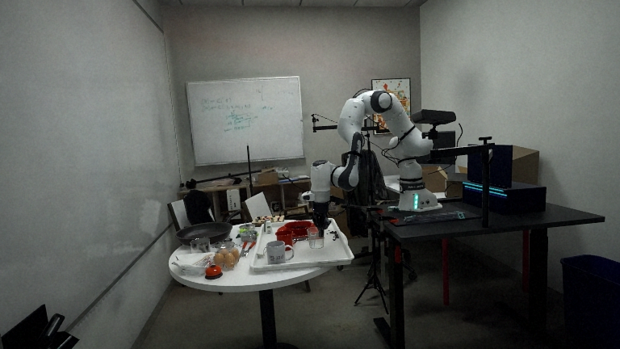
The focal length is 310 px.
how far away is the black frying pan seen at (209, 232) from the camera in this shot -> 1.91 m
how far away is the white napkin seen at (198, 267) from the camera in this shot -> 1.31 m
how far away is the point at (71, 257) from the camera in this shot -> 1.36 m
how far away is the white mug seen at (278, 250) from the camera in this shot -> 1.32 m
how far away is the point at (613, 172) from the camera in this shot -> 1.77 m
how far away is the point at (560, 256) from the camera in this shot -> 2.13 m
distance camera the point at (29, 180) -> 1.15 m
